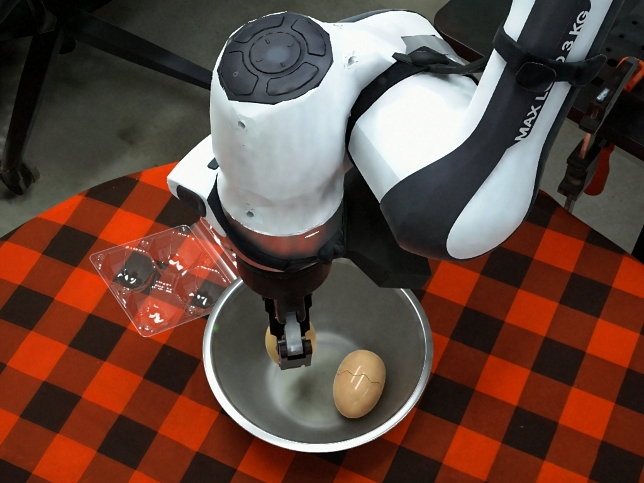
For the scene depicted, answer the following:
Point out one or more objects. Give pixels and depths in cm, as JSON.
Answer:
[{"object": "egg", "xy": [351, 383], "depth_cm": 91.8}]

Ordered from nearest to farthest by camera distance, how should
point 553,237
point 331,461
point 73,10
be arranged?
point 331,461 → point 553,237 → point 73,10

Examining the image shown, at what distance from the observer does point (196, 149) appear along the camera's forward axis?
0.779 metres

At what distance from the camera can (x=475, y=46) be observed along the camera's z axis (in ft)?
3.516

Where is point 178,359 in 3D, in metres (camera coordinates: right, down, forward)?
(-0.134, 0.110, 0.980)

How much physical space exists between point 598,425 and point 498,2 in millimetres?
453

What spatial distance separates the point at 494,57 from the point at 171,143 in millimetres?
1563

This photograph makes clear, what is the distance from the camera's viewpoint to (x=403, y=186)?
635 mm

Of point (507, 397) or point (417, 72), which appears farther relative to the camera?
point (507, 397)

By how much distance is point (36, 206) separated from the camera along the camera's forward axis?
200.7cm

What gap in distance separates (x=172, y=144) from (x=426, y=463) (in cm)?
129.4

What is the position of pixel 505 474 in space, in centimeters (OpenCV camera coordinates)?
(16.0, 20.3, 91.6)

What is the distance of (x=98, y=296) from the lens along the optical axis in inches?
40.10

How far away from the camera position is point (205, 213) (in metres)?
0.759

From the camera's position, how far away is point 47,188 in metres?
2.031

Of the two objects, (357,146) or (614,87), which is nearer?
(357,146)

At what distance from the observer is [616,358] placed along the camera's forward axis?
0.981 m

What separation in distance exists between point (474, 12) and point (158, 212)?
1.275 ft
